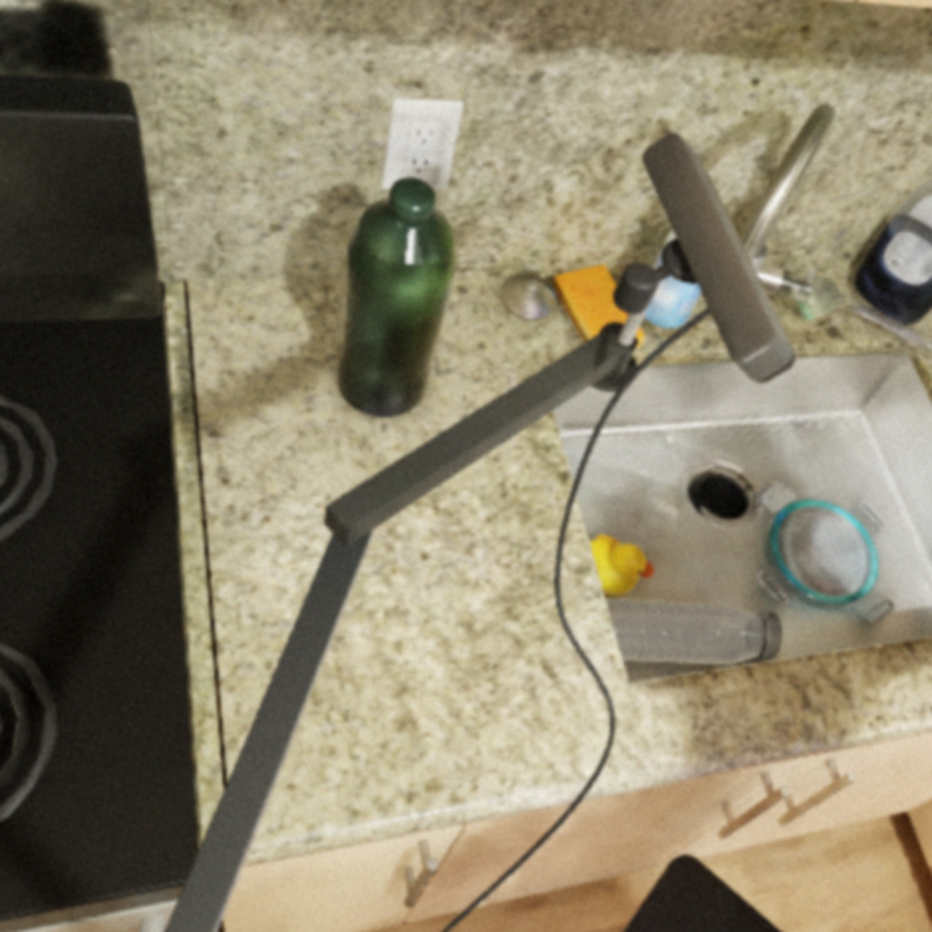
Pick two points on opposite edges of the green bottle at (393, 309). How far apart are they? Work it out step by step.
Actual span ≈ 9.4 cm
Edge pixels: (344, 298), (442, 321)
Apparent span = sqrt((442 - 344)^2 + (321 - 298)^2) = 101 px
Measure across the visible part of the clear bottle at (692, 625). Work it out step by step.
Actual span ≈ 6.9 cm
Edge pixels: (691, 663), (694, 602)
Apparent span = sqrt((694 - 691)^2 + (663 - 602)^2) = 61 px
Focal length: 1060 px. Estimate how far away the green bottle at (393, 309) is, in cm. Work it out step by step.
Depth = focal length * actual span / apparent span = 1060 * 9.4 / 101 = 98.7 cm
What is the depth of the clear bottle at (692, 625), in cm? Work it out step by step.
Depth = focal length * actual span / apparent span = 1060 * 6.9 / 61 = 119.9 cm
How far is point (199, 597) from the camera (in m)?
0.966
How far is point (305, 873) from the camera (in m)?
1.105
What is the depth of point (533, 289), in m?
1.238
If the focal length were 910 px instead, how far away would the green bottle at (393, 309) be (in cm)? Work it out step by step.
Depth = focal length * actual span / apparent span = 910 * 9.4 / 101 = 84.7 cm
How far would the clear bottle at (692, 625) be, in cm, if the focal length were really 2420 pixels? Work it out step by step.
Depth = focal length * actual span / apparent span = 2420 * 6.9 / 61 = 273.7 cm
